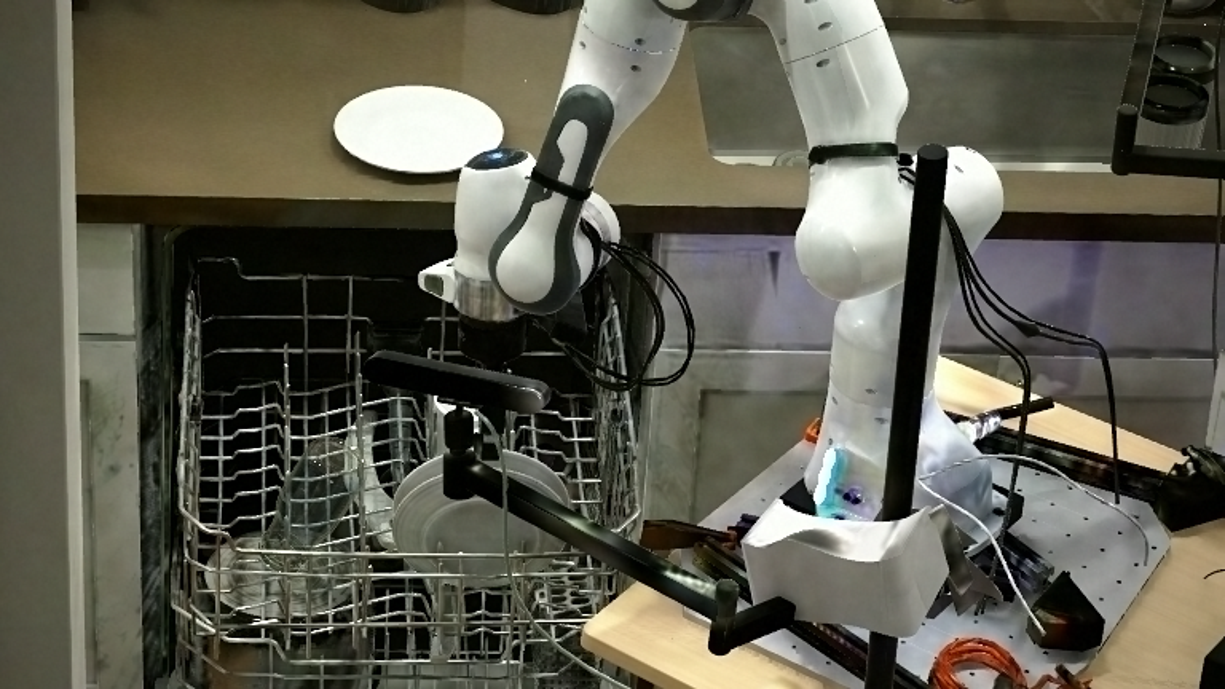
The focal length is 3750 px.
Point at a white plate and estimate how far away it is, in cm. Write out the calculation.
Location: (461, 129)
Endpoints: (334, 129), (503, 129)
Apparent size = 503 - 334 = 169 px
Actual size: about 20.2 cm
Distance = focal length * actual size / apparent size = 3750 * 20.2 / 169 = 448.2 cm
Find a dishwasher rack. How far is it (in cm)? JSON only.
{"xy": [370, 503], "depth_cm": 446.1}
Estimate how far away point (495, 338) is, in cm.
410.6
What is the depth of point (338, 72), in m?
4.62
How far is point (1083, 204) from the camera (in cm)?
446.1
